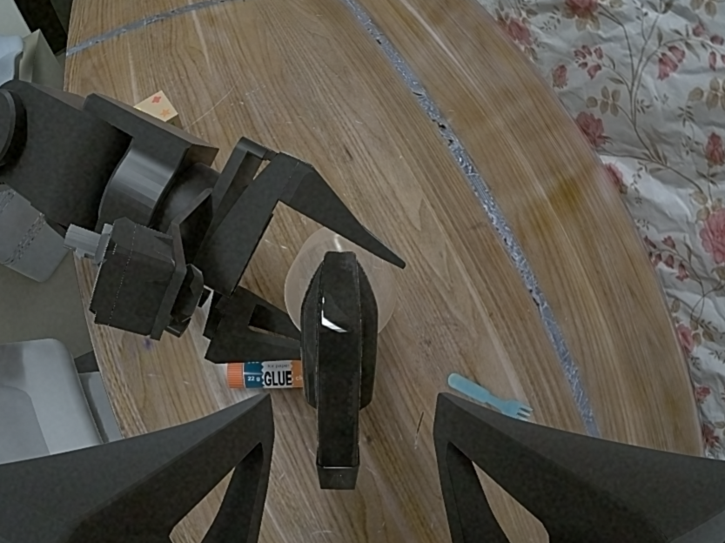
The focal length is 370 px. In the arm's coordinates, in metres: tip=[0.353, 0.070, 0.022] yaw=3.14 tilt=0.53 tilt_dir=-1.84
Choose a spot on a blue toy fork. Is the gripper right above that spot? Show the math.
Blue toy fork: at (453, 380)
Spot straight below the gripper: (340, 407)
Offset right in the image ≈ 0.144 m
Offset up in the image ≈ 0.003 m
Image right, in the arm's axes = (cos(yaw), sin(yaw)) = (cos(3.14), sin(3.14)) = (-1.000, 0.002)
Image up, in the arm's axes = (-sin(yaw), cos(yaw)) = (-0.002, -1.000)
Move = offset right × image right + offset up × image up = 0.144 × (-1.000, 0.002) + 0.003 × (-0.002, -1.000) = (-0.144, -0.003) m
New position = tip + move = (0.353, 0.070) + (-0.144, -0.003) = (0.209, 0.067) m
Distance to move = √((-0.144)² + (-0.003)²) = 0.144 m
Lined up (within 0.02 m)? 0.144 ≥ 0.02, so no
